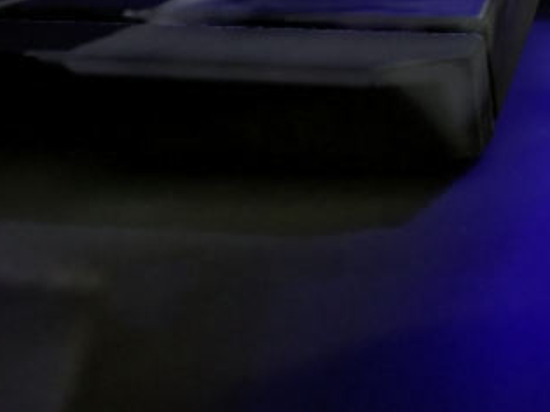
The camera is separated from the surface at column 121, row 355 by 489 mm.
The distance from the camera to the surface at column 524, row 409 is 473 mm.
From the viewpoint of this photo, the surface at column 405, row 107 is 506 mm away.
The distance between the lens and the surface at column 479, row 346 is 483 mm.
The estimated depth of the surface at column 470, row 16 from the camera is 508 mm.
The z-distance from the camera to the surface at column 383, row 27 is 510 mm.
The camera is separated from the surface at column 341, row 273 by 496 mm.
